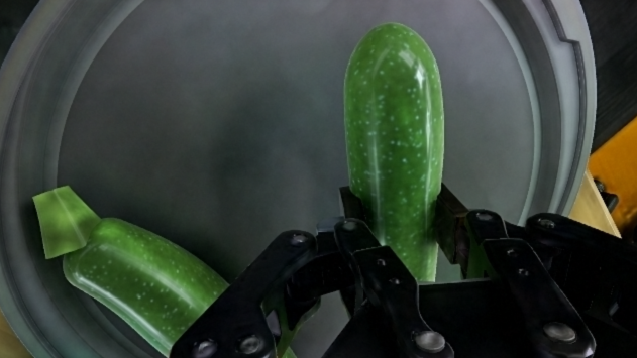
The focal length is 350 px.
The actual distance between the surface at 129,126 and the zucchini at 385,90 is close to 0.124 m.
The surface at 254,133 appears at a camera distance of 0.187 m.
Straight-line distance, the surface at 254,133 to the surface at 311,131: 0.031 m.
Between the zucchini at 385,90 and the surface at 515,353, the lens is nearest to the surface at 515,353.
distance from the surface at 535,257 to the surface at 424,326 is roughly 0.039 m
